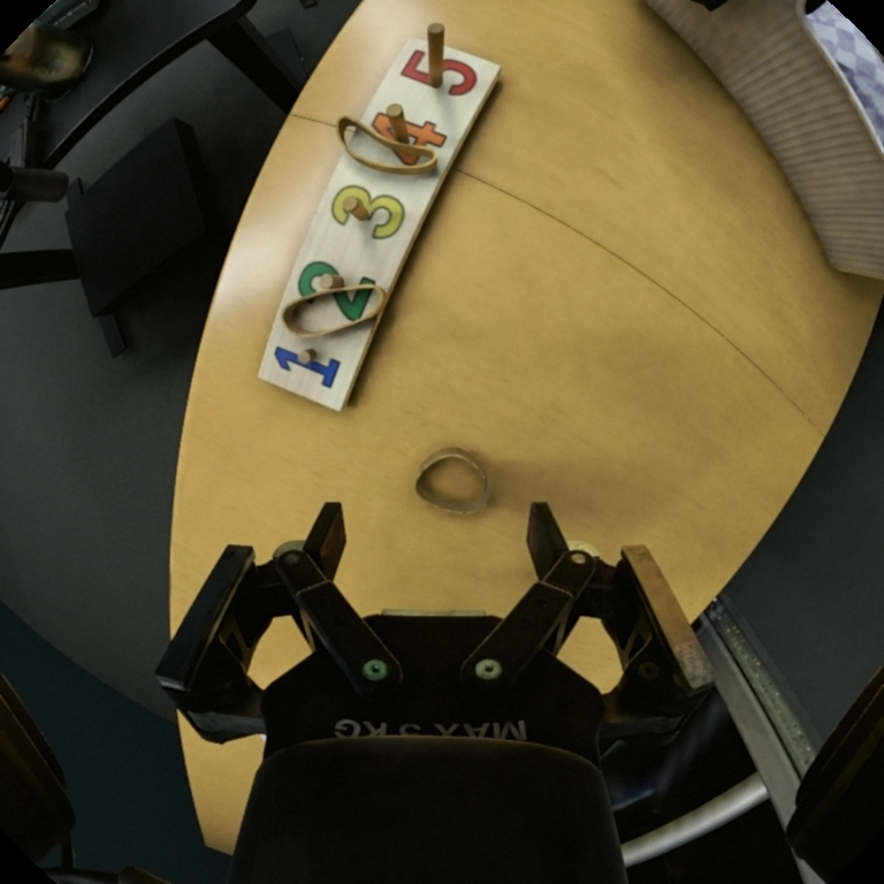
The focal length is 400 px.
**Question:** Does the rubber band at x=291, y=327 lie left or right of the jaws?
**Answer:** For the rubber band at x=291, y=327, it's left.

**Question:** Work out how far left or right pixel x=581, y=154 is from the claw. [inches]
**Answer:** It's 3.1 in to the right.

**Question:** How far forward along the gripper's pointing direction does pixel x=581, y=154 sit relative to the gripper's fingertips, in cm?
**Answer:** I'd say 6.4 cm.

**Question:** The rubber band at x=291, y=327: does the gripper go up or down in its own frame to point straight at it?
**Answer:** It's up in the gripper's frame.

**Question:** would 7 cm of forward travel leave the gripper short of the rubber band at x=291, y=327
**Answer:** no

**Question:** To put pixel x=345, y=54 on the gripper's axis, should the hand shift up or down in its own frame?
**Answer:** It's up in the gripper's frame.

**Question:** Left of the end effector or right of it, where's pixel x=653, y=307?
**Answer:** That's right.

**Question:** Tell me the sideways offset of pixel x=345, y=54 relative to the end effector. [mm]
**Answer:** 53 mm to the left or so.

